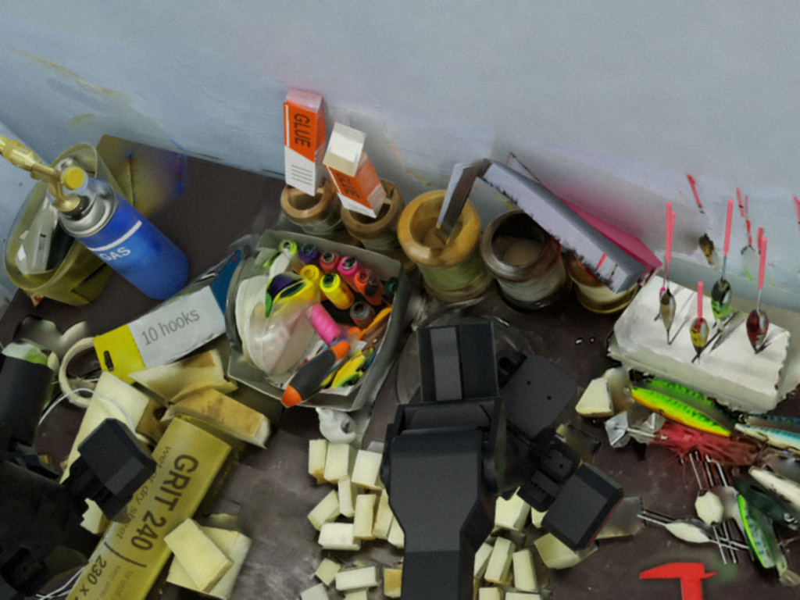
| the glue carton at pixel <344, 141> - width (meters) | 0.043 |
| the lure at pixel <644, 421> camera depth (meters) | 1.012 |
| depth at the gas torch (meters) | 1.078 |
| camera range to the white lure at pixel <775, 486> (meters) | 0.943 |
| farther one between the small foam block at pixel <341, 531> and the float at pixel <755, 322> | small foam block |
